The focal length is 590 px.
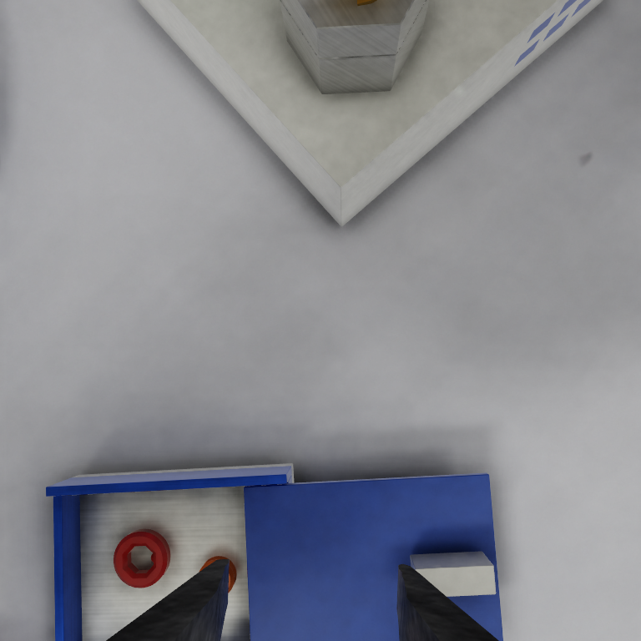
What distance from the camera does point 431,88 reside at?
0.552 ft

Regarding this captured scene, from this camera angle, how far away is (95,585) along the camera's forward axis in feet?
0.650

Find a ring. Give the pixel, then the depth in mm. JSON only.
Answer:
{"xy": [123, 566], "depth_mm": 193}

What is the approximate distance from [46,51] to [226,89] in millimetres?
79

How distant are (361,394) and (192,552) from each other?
78 millimetres

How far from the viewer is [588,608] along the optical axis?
0.647 ft

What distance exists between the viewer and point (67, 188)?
0.219 meters

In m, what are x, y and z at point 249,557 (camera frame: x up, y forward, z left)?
(-0.073, 0.181, 0.022)

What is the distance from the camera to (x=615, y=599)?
0.647ft

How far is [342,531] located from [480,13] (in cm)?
15.8

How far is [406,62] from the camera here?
16.9 centimetres

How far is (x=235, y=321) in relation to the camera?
8.32 inches

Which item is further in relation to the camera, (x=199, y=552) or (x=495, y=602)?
(x=199, y=552)

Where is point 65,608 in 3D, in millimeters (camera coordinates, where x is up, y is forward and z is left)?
(-91, 187, 81)

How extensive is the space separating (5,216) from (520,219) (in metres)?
0.189

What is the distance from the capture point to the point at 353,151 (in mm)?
168

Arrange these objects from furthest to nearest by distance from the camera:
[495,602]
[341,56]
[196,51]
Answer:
[196,51]
[495,602]
[341,56]
